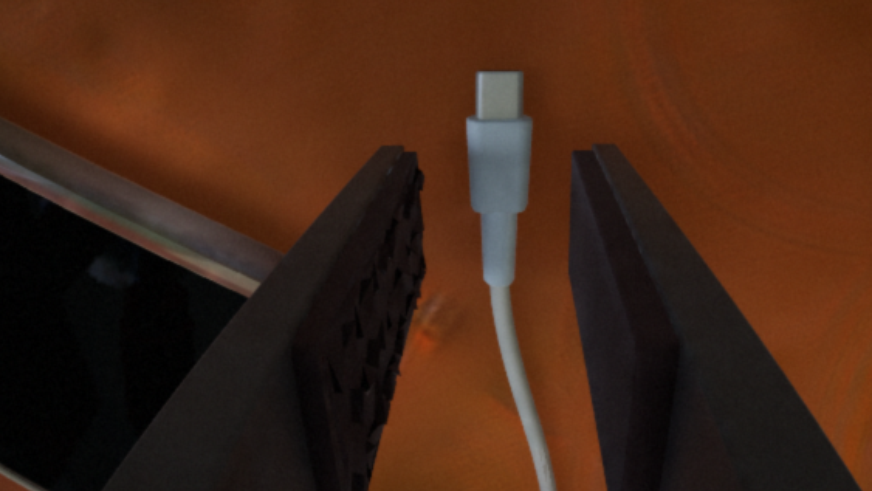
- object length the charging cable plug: 0.03 meters
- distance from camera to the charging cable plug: 0.10 meters
